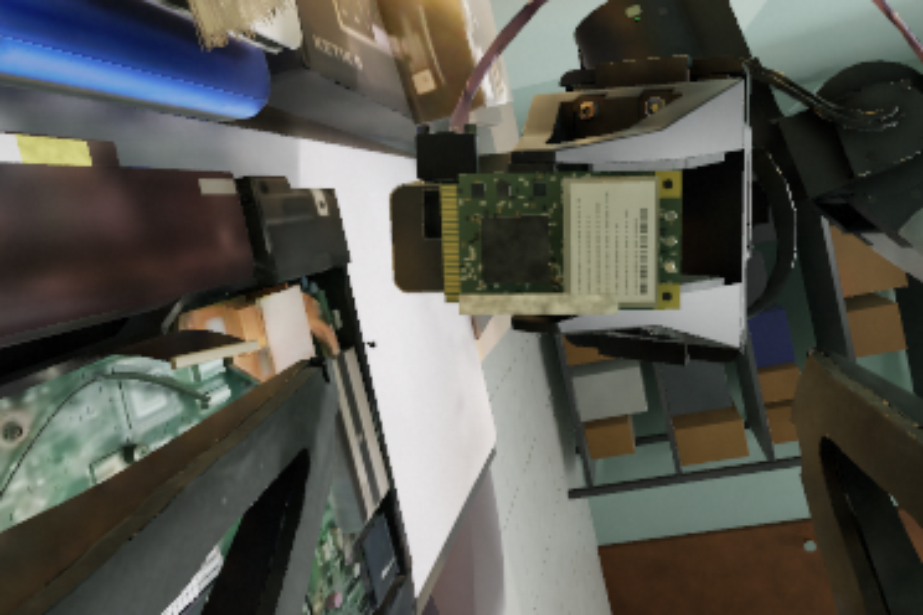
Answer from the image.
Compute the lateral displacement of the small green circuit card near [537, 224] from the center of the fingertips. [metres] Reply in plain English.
Seen from the wrist camera, the small green circuit card near [537, 224] is offset from the fingertips by 0.005 metres to the left.
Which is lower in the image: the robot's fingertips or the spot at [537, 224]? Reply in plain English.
In the image, the robot's fingertips appear lower than the spot at [537, 224].
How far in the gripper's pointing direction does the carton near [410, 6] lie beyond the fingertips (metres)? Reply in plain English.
The approach-axis offset between the TCP and the carton near [410, 6] is 0.344 metres.
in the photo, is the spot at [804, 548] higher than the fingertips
No.
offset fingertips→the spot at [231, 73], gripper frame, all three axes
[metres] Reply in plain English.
Reaching the spot at [231, 73] means the fingers travel 0.129 metres to the left, 0.005 metres up and 0.165 metres forward.
